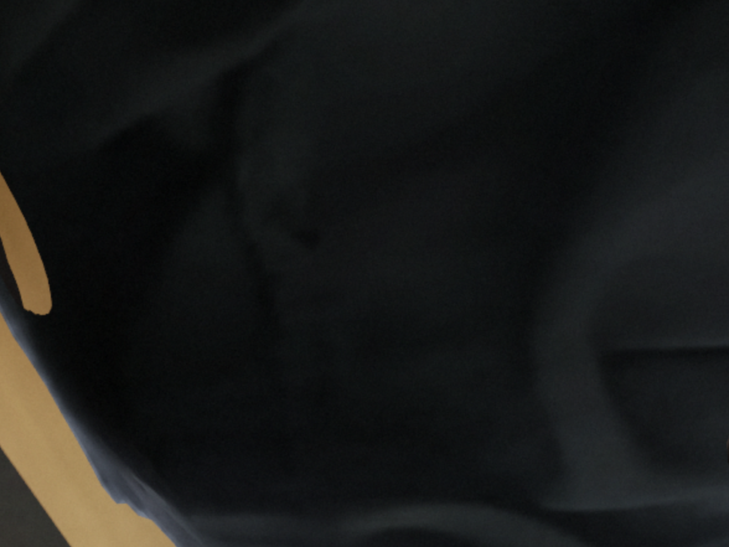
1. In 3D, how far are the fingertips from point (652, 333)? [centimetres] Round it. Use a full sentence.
The distance from the fingertips to point (652, 333) is 15 cm.
